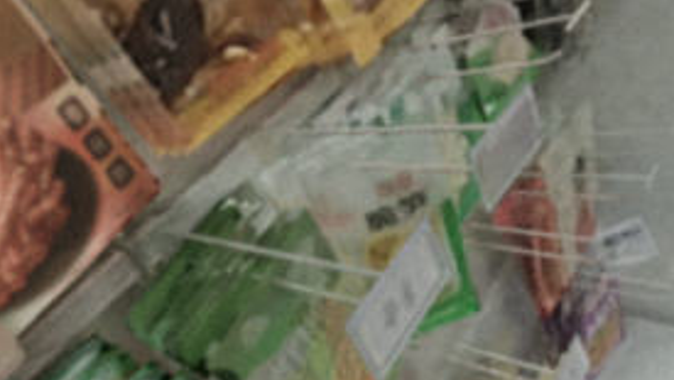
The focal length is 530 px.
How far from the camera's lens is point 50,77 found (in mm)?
341

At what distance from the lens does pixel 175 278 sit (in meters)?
0.462

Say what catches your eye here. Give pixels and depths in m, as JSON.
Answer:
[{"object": "packet", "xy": [307, 177], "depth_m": 0.495}]

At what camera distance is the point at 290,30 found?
47.8cm

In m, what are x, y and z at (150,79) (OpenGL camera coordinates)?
(-0.136, 0.080, -0.414)

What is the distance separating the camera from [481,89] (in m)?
0.655

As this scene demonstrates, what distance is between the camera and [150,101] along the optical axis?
1.373 feet

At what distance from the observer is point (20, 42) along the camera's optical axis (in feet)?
1.074

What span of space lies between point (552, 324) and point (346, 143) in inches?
27.36

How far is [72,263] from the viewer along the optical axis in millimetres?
347

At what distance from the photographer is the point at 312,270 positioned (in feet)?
1.424

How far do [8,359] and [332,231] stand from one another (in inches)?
11.78

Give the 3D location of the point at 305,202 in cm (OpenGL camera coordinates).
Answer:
(-2.8, -1.4, -52.0)
